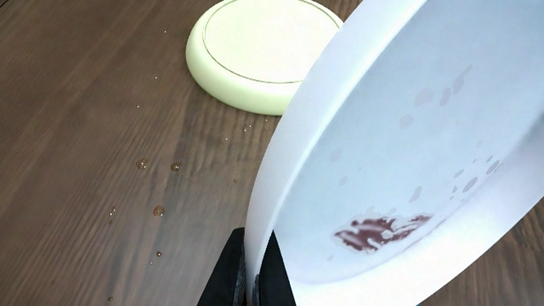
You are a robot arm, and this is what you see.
**Who's closer to the camera, the spot at pixel (450,137) or the spot at pixel (268,132)? Answer in a sentence.**
The spot at pixel (450,137) sits closer.

**depth of the spot at pixel (233,53) relative to the spot at pixel (336,63), how much more
[meters] No need to be exact. Tell me briefly.**
0.31 m behind.

**Any idea how far the spot at pixel (233,53) is from the spot at pixel (19,232), in meters? No need to be exact. Tell me briefly.**
Estimated: 0.23 m.

